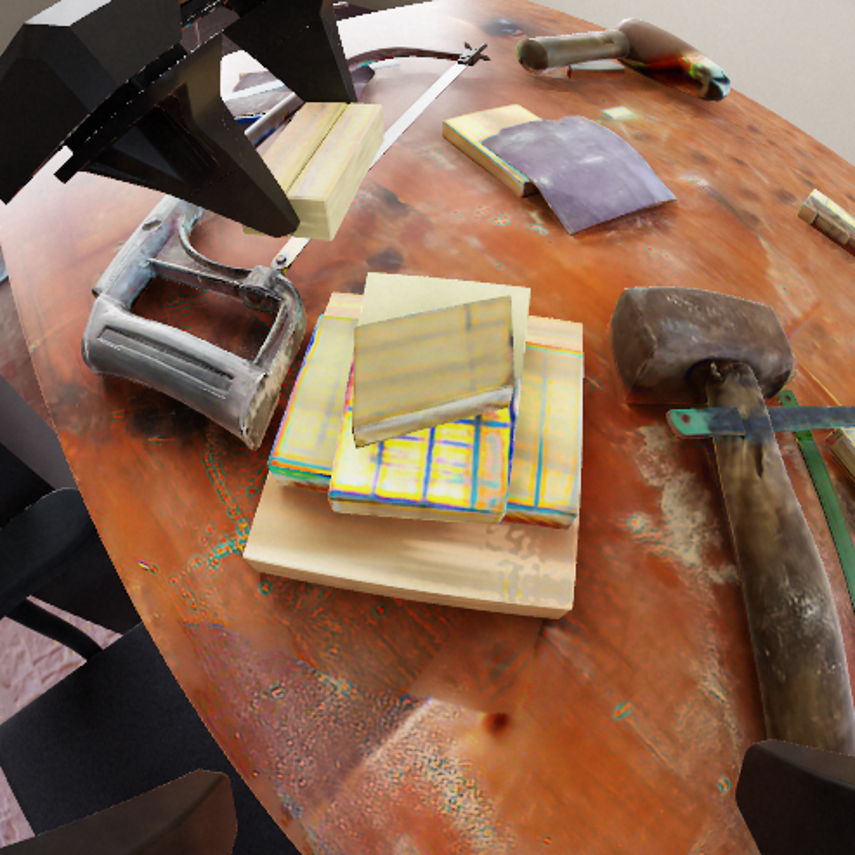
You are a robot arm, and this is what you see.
Input: What's the approach distance from the fingertips to the brown hammer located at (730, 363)? No need to be exact.
Output: 15 cm.
Input: I need the approach-axis distance from the fingertips to the grey metal hacksaw located at (127, 340). No need to be exact.
Output: 18 cm.
Input: Would a 6 cm advance of the TCP along its approach vector fall short of the pale wood offcut located at (424, 359)? Reply YES or NO.
Output: YES.
